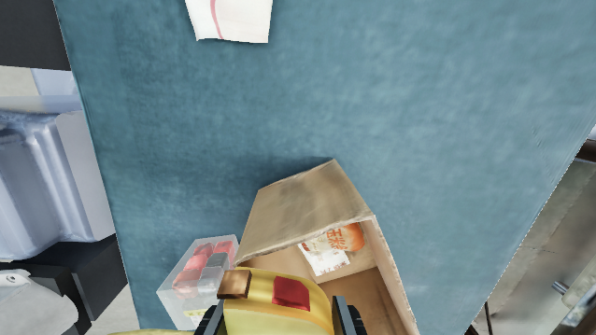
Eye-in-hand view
The yellow tape measure located at (262, 304) is at a depth of 4 in.
distance from point (408, 234) to the yellow tape measure located at (262, 304) is roughly 13 in
The estimated distance from point (309, 225) to point (538, 151) is 15 in.
The camera sees point (408, 234) at a depth of 14 in.
Along the camera's viewing axis, point (538, 151) is 13 in out.
From the lens, point (58, 138) is about 14 in away.
The estimated depth of point (309, 225) from the camera is 7 in.
Along the camera's viewing axis, point (266, 247) is 7 in out.
